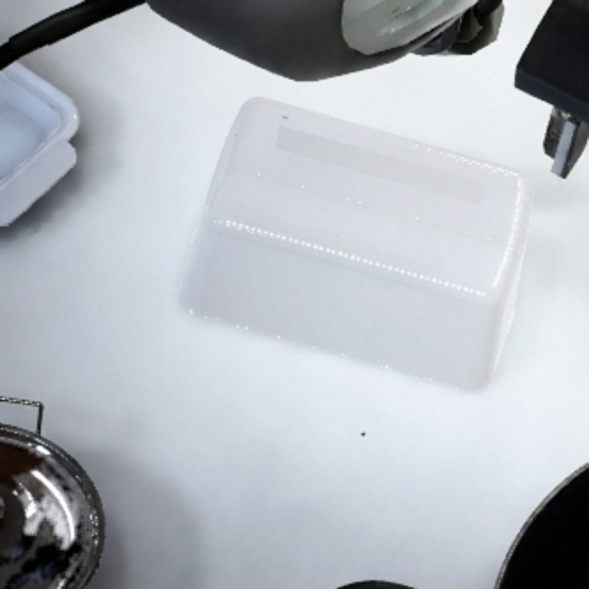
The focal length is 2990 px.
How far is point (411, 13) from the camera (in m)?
0.580
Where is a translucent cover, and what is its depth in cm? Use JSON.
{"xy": [299, 259], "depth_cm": 128.0}
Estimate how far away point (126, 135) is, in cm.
137.1
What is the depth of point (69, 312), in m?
1.309
